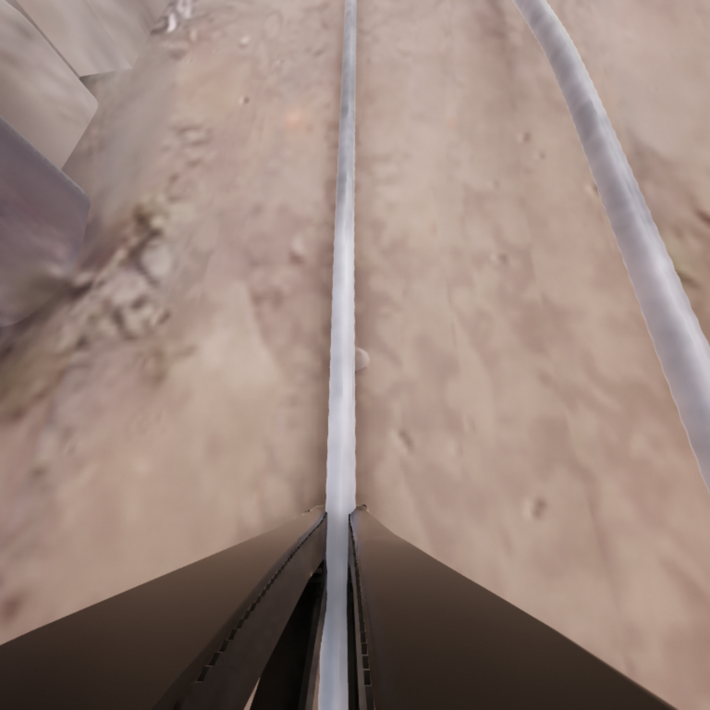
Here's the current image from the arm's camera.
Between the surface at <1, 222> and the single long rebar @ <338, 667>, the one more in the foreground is the single long rebar @ <338, 667>.
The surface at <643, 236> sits 70 mm from the camera.
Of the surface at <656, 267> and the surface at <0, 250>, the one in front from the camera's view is the surface at <656, 267>.
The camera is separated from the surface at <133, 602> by 22 mm.
